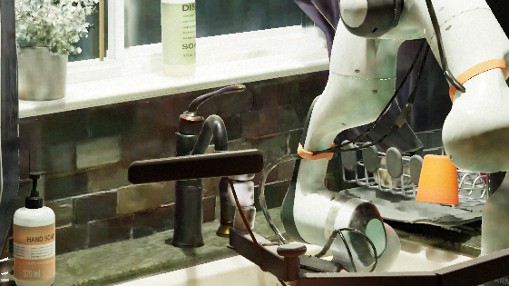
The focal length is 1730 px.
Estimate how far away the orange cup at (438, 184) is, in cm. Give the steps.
Actual span ≈ 8.5 cm
Endpoints: (437, 203), (441, 155)
Apparent span = √((441 − 437)² + (203 − 155)²) = 48 px
Depth = focal length × actual span ÷ apparent span = 1730 × 8.5 ÷ 48 = 306.4 cm
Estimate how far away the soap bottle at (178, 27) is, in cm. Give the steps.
Actual span ≈ 6.2 cm
Endpoints: (161, 27), (195, 27)
Apparent span = 195 − 161 = 34 px
Depth = focal length × actual span ÷ apparent span = 1730 × 6.2 ÷ 34 = 315.5 cm
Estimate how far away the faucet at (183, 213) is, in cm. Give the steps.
Actual span ≈ 4.9 cm
Endpoints: (174, 214), (202, 213)
Apparent span = √((202 − 174)² + (214 − 213)²) = 28 px
Depth = focal length × actual span ÷ apparent span = 1730 × 4.9 ÷ 28 = 302.8 cm
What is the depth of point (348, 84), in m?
2.84
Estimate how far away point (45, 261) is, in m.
2.77
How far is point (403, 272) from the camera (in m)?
2.19
